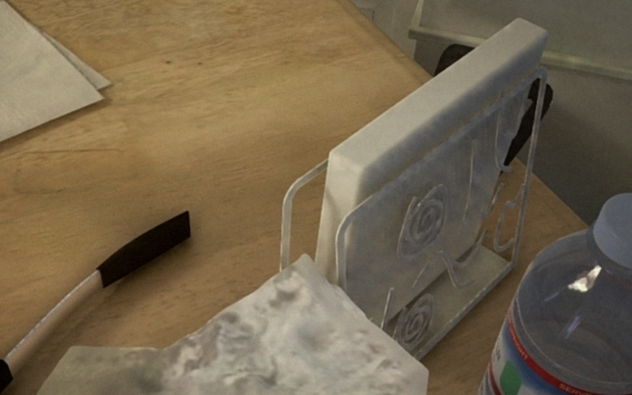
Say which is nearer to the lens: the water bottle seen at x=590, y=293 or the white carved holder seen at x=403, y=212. water bottle
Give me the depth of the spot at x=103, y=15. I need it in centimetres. 70.7
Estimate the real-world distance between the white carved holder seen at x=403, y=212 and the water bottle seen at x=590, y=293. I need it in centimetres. 12.7
